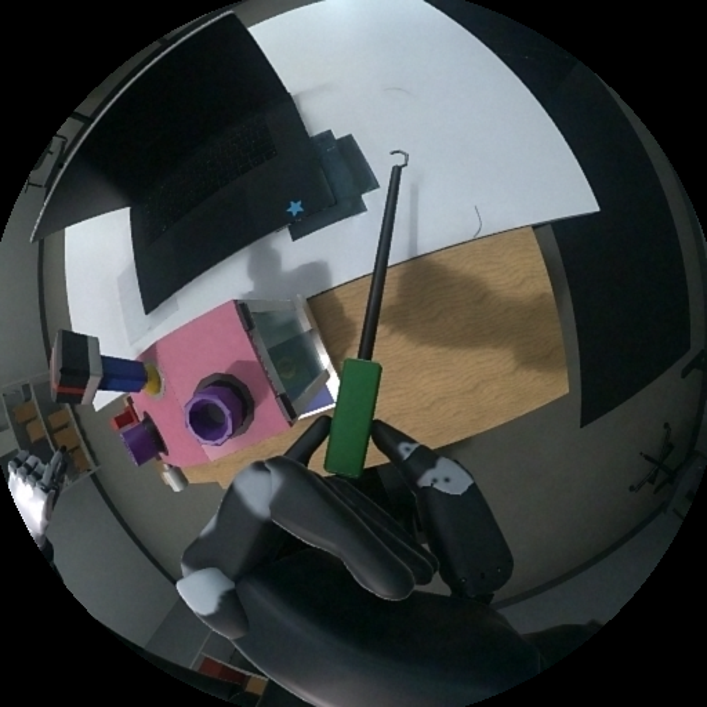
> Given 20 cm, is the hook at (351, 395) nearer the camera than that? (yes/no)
Yes.
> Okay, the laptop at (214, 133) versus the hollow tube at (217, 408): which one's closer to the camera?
hollow tube
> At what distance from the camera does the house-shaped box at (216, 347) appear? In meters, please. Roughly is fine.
0.17
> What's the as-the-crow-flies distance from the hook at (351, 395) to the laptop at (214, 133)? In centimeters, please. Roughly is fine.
47
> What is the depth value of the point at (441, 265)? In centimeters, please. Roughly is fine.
29
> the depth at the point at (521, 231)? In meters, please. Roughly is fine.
0.26
